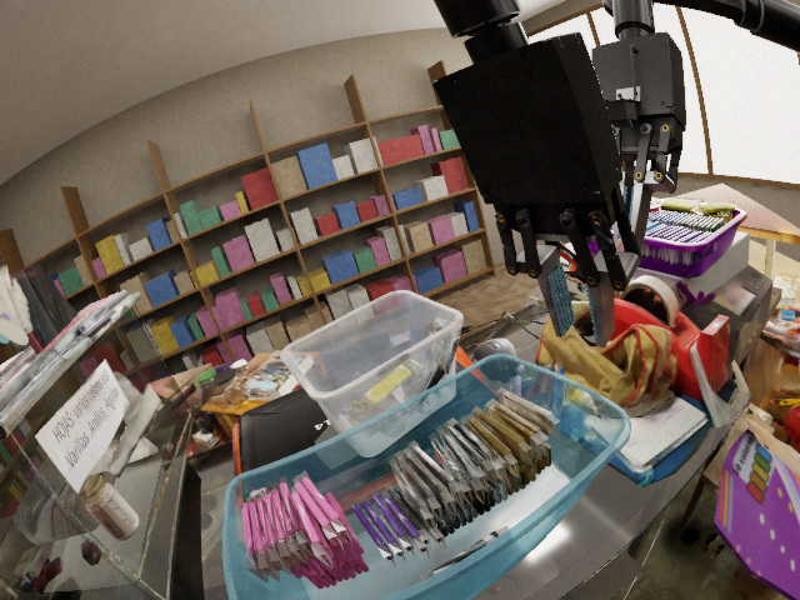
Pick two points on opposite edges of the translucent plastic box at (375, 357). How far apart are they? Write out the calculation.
True size ~ 19.2 cm
Edge pixels: (307, 393), (461, 313)
Apparent size = sqrt((461 - 307)**2 + (393 - 313)**2) = 174 px
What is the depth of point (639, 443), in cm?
33.2
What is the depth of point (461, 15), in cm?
15.9
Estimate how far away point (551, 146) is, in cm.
18.3
